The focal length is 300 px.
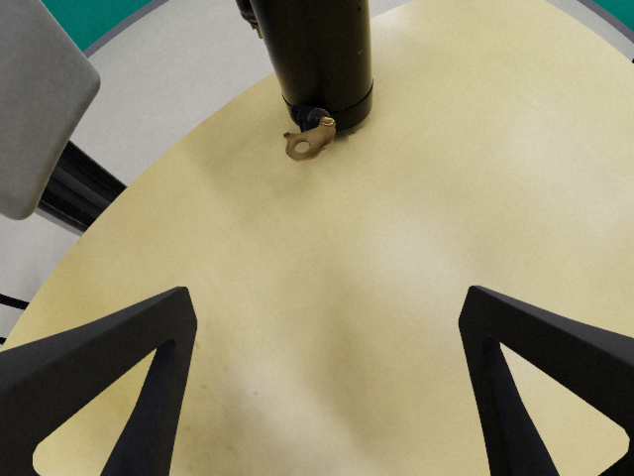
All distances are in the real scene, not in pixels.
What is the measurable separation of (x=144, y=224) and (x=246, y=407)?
0.500 ft

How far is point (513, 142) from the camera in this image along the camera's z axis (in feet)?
0.597

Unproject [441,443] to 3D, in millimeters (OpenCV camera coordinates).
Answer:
(68, 112, 127)

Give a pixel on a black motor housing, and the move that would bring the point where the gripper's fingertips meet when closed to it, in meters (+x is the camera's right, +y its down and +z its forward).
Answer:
[324, 82], offset (0.000, -0.105, 0.074)

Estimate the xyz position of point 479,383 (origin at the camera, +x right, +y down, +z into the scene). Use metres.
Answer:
(0.042, 0.038, 0.064)

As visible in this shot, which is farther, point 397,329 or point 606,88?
point 606,88

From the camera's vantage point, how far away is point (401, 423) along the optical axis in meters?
0.136

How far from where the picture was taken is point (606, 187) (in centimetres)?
15.6

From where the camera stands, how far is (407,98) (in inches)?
8.19

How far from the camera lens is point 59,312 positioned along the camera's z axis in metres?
0.194

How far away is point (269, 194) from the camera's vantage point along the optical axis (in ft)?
0.642

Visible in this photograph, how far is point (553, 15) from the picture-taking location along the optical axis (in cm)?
23.8

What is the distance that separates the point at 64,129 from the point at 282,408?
28.7cm

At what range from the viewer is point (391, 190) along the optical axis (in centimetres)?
18.3

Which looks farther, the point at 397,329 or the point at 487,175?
the point at 487,175

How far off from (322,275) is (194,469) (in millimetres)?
152

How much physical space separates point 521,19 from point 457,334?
37.3 cm

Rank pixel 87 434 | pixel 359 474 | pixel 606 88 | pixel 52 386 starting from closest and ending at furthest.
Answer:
pixel 52 386, pixel 359 474, pixel 87 434, pixel 606 88
